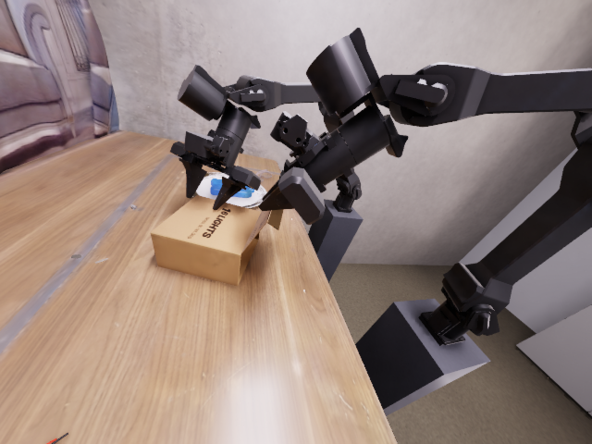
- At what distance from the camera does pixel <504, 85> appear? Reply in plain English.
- The camera is 0.191 metres from pixel <504, 85>.
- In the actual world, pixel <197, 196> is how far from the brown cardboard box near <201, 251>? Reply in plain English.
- They're about 0.165 metres apart.
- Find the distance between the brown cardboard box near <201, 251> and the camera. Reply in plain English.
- Its depth is about 0.317 metres.
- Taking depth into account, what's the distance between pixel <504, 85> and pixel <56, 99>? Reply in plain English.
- Best guess: 1.008 metres.
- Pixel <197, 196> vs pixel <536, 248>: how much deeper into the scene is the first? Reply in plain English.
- Estimated 0.160 metres.
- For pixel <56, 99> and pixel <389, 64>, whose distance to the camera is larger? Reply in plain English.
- It would be pixel <389, 64>.
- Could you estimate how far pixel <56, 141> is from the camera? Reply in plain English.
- The depth is 0.578 metres.
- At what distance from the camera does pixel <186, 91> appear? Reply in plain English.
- Its depth is about 0.306 metres.
